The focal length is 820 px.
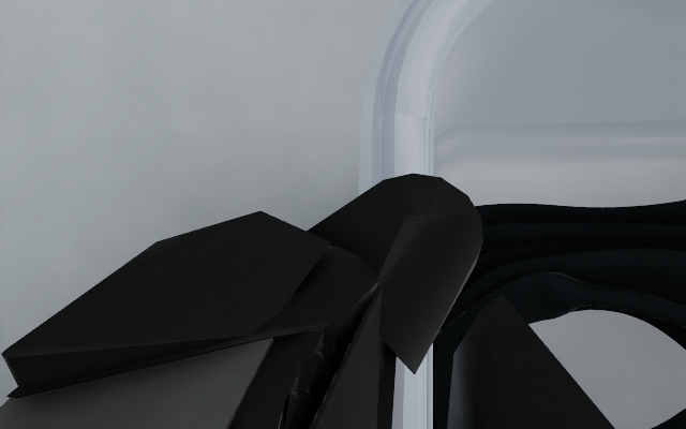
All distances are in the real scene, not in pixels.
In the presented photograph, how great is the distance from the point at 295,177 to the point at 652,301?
0.08 metres

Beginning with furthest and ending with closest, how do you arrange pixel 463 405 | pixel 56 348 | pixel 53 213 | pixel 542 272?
pixel 53 213 > pixel 542 272 > pixel 463 405 > pixel 56 348

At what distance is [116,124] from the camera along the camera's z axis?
157mm

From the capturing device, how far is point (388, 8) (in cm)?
16.4

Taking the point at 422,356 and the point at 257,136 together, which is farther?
the point at 257,136

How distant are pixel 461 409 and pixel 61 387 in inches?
1.58

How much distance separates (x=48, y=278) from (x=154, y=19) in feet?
0.17

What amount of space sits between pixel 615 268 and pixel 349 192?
69mm

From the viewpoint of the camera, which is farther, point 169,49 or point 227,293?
point 169,49

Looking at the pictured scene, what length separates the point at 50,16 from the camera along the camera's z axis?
0.16m

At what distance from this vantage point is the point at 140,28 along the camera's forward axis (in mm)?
158

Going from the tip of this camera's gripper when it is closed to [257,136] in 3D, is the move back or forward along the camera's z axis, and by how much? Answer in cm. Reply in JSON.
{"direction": "forward", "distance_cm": 7.4}

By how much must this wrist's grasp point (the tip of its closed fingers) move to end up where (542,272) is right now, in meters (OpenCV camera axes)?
(0.016, -0.008, 0.015)

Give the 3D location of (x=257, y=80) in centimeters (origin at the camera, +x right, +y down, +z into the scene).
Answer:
(-1.7, -2.6, 16.0)

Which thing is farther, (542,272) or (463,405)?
(542,272)

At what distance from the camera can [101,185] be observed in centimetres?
15.6

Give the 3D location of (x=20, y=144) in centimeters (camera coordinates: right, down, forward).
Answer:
(-6.1, -1.3, 15.5)

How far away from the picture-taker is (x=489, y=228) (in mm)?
112

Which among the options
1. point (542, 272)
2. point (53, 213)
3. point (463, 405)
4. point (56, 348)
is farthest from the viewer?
point (53, 213)

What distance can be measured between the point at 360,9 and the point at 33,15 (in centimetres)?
6.3

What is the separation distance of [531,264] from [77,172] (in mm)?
92

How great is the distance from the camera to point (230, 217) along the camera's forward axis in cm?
15.8

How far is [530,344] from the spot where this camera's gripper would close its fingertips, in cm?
1.4

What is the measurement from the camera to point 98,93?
0.515 feet

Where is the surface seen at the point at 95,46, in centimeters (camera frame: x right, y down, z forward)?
(-4.7, -3.2, 15.7)

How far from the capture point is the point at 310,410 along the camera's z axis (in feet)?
0.15

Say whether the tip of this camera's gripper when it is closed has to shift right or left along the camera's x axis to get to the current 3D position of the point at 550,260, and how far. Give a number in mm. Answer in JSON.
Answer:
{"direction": "right", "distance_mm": 17}
